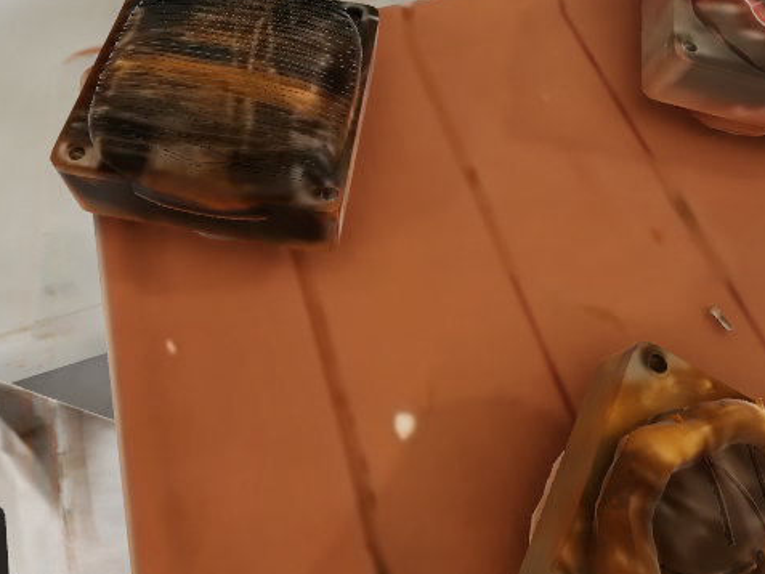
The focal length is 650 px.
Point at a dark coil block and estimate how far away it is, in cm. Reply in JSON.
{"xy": [204, 148], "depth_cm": 16.6}
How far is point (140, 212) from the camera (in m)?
0.187
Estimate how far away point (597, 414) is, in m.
0.151
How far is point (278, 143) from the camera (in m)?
0.167
